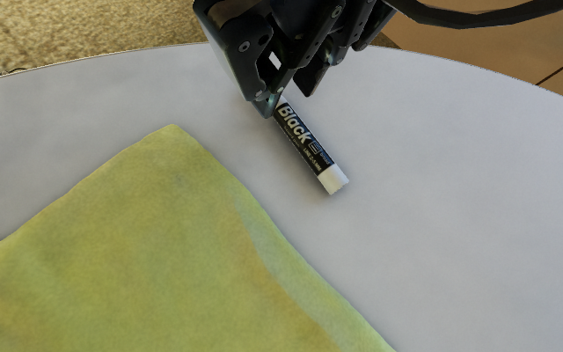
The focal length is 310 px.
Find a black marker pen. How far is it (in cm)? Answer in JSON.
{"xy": [330, 183], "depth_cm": 23.6}
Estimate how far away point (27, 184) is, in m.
0.204
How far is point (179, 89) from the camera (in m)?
0.254
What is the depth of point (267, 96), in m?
0.198
